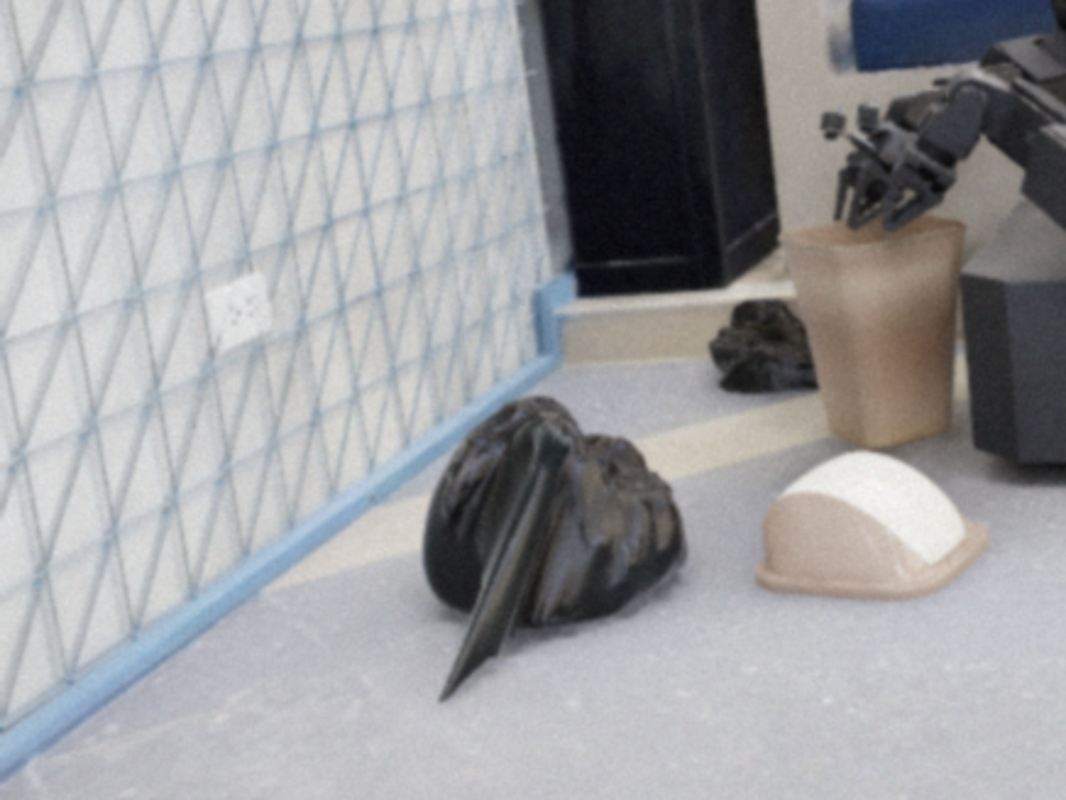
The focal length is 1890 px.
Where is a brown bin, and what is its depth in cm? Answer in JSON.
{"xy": [871, 285], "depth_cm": 227.8}
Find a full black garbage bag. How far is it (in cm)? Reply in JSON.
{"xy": [551, 497], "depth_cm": 183.0}
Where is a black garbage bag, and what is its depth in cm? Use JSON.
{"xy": [786, 360], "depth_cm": 268.8}
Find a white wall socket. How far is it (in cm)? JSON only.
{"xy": [245, 324], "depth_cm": 212.7}
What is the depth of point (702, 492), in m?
2.259
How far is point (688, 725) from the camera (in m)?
1.606
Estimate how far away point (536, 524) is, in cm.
181.1
